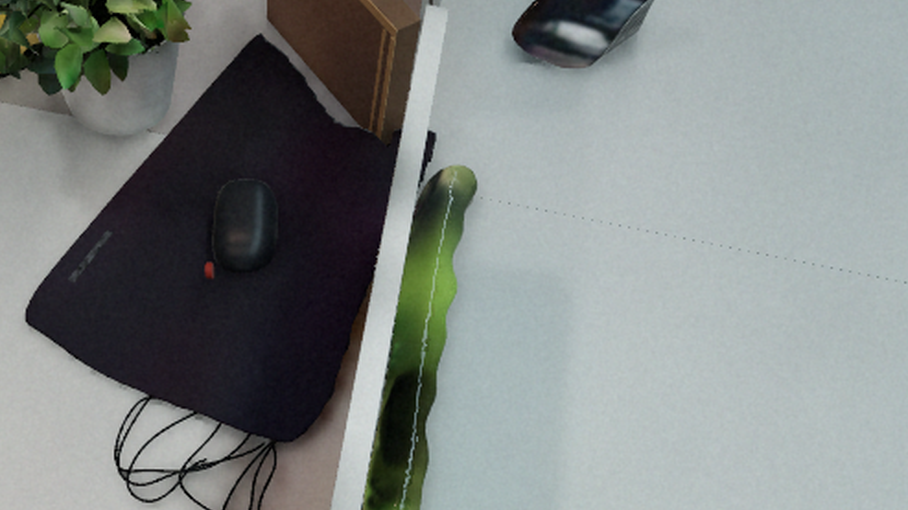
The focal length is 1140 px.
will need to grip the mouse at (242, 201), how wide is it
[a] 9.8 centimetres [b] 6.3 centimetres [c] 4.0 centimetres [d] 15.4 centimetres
[b]
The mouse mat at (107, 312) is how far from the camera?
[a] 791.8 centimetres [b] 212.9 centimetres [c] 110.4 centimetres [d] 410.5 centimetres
[c]
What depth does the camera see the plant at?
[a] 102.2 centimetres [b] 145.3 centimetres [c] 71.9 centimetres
[a]
